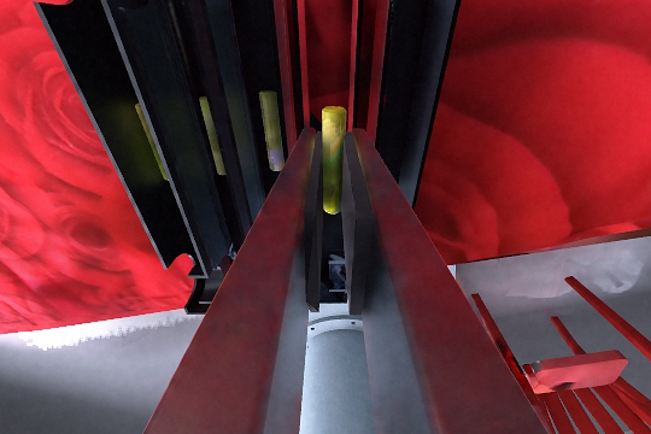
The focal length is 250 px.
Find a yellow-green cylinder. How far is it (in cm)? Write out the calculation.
Pixel: (274, 128)
Edges: (267, 90), (276, 170)
Span in the image = sqrt((276 - 267)^2 + (170 - 90)^2) = 81 px
Actual span ≈ 3.7 cm
Depth = focal length * actual span / span in the image = 250 * 3.7 / 81 = 11.4 cm
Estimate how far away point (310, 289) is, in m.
0.05
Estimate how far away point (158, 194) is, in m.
0.13
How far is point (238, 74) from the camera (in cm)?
10.4
